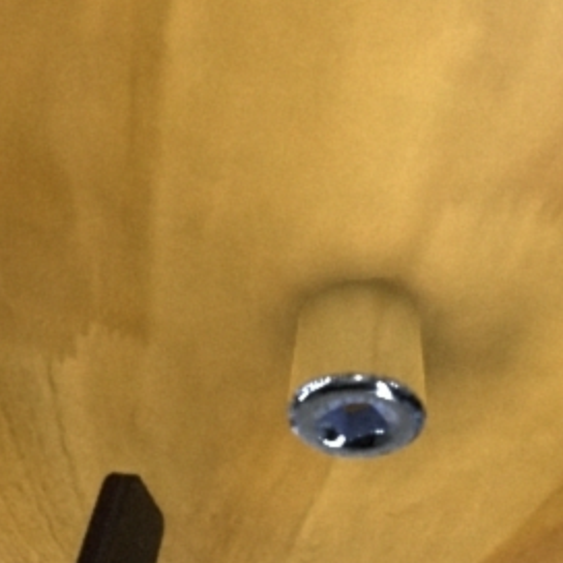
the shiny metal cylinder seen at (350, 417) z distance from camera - 11.8 centimeters.
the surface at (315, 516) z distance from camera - 19.3 centimeters.
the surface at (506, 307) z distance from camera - 12.2 centimeters.
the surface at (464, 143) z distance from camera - 9.9 centimeters.
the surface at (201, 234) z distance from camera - 12.1 centimeters.
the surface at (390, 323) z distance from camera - 11.2 centimeters.
